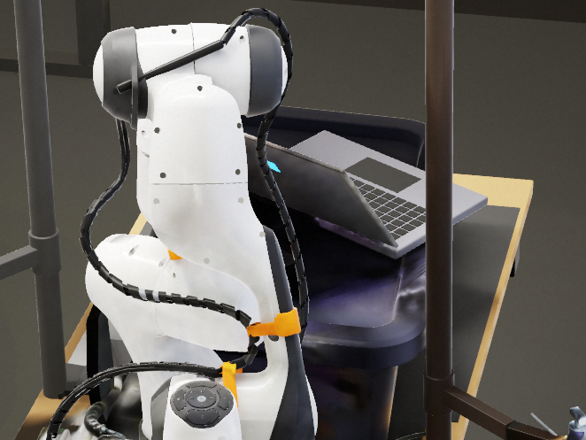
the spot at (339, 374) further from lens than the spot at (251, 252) Yes
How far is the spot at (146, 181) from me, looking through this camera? 9.9 feet
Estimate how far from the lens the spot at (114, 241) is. 10.2 feet
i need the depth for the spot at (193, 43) 9.4 feet
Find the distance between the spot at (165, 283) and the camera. 10.0 feet
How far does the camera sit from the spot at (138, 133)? 9.8 feet
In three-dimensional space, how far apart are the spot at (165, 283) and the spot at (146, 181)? 0.4 feet
